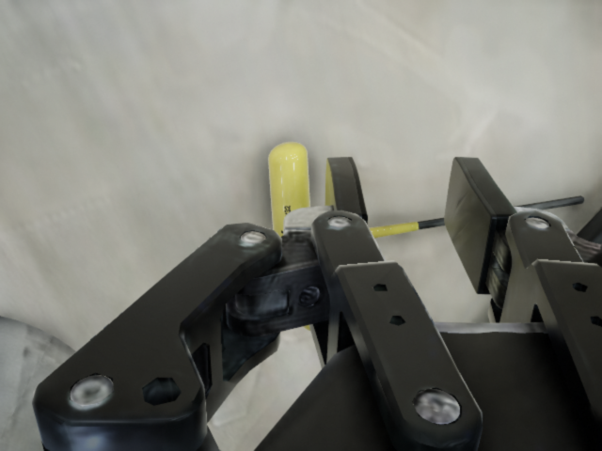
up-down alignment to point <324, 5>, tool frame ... up 1.7 inches
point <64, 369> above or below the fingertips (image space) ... below
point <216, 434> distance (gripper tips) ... 6.6 inches
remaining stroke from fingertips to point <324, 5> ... 1.6 inches
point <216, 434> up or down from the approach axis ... down
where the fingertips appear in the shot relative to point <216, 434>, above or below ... above
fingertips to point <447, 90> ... 1.9 inches
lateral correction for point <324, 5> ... left
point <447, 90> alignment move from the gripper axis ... right 0.9 inches, then up 0.6 inches
